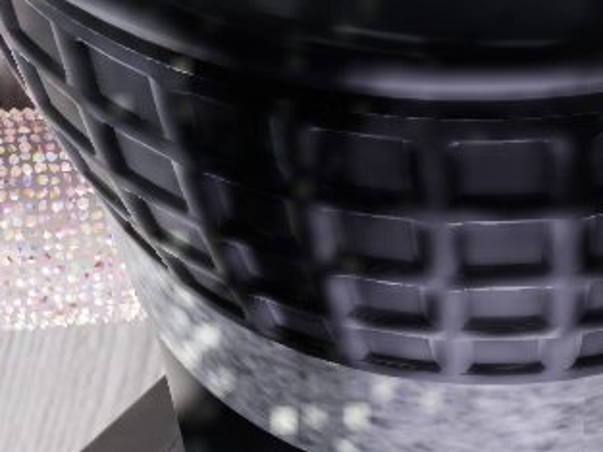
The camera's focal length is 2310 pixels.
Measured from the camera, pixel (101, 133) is 3 inches away.
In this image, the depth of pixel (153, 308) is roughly 4 inches.
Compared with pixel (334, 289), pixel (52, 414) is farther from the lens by 17 inches.
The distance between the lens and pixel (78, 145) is 3 inches.
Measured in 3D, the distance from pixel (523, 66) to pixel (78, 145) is 1 inch.
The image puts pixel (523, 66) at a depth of 3 inches.
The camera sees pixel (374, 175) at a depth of 3 inches.
